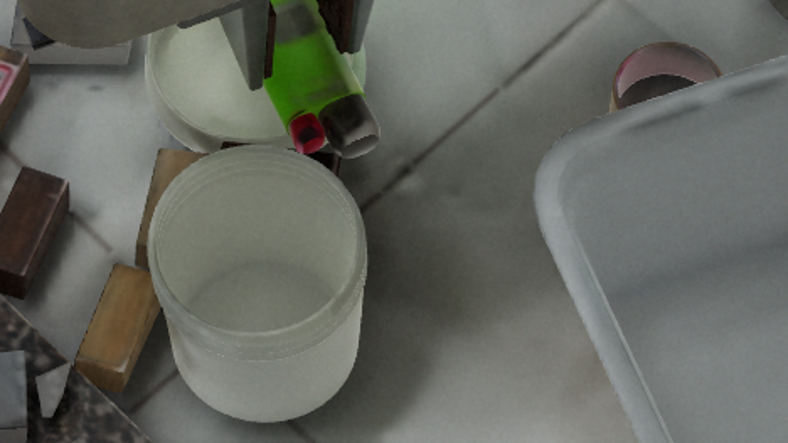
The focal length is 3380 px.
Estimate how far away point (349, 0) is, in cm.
87.7
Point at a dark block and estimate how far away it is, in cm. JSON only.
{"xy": [10, 265], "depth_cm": 90.5}
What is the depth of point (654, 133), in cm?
85.0
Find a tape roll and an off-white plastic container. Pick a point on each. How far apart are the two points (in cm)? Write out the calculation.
Tape roll: at (657, 53), depth ≈ 93.3 cm
Off-white plastic container: at (287, 297), depth ≈ 91.4 cm
Offset in the image plane ≈ 12.2 cm
Depth offset = 93.3 − 91.4 = 1.9 cm
Straight-line distance = √(offset in the image plane² + depth offset²) = √(12.2² + 1.9²) = 12.3 cm
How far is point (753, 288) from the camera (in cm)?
90.8
